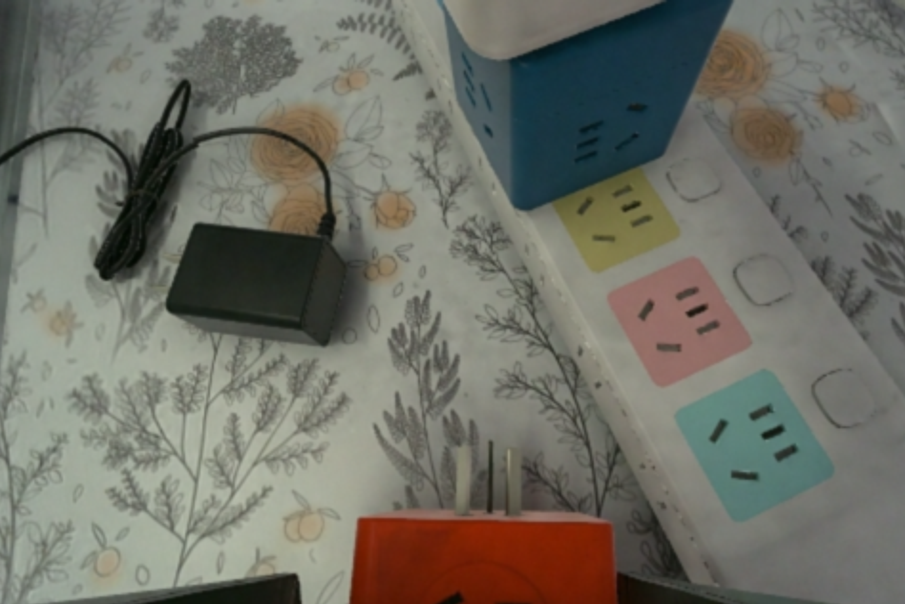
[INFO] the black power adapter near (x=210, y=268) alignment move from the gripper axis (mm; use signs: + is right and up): -88, 96
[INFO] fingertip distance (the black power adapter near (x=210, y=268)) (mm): 135
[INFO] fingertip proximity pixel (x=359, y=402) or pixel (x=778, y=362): pixel (x=359, y=402)
